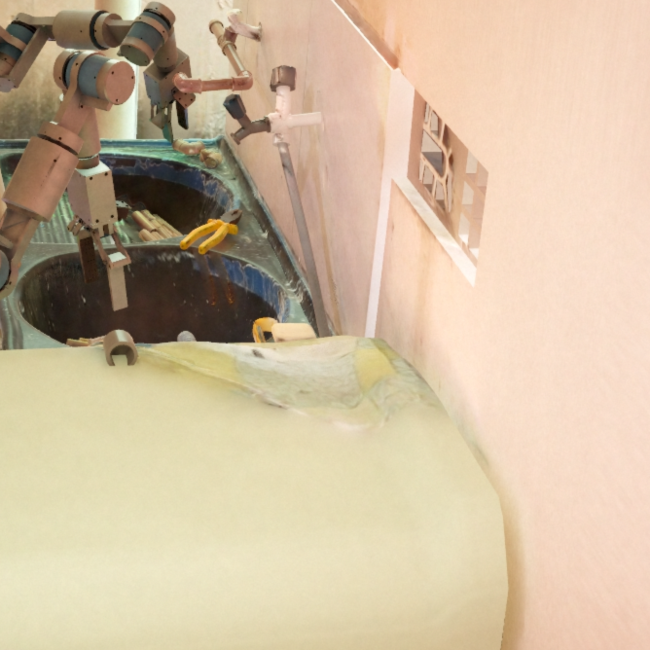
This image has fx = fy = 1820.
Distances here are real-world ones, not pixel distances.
Say how far pixel (280, 114) is from pixel (140, 431).
About 0.80 m
Report the point-to-point distance between the pipe assembly near (241, 29) and the brown c-shaped ring near (111, 343).
About 1.06 m
Please determine whether the brown c-shaped ring near (111, 343) is closer to the camera than the pipe assembly near (241, 29). (Y/N)
Y
